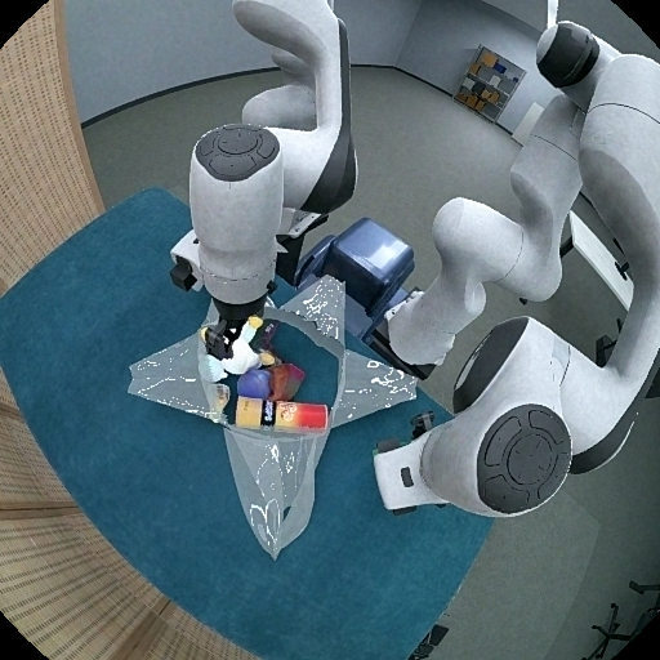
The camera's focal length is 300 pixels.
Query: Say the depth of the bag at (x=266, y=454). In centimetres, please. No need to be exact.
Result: Its depth is about 47 cm.
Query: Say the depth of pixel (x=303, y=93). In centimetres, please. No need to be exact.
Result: Its depth is about 45 cm.
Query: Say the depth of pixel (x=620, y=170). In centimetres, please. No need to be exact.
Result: Its depth is about 13 cm.
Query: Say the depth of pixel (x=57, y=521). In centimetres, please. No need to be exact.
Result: Its depth is about 53 cm.
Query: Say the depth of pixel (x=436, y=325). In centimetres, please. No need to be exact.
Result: Its depth is about 56 cm.
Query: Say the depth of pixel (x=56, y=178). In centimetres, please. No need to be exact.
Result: Its depth is about 76 cm.
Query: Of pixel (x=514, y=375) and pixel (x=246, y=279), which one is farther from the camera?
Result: Pixel (x=246, y=279) is the farther one.
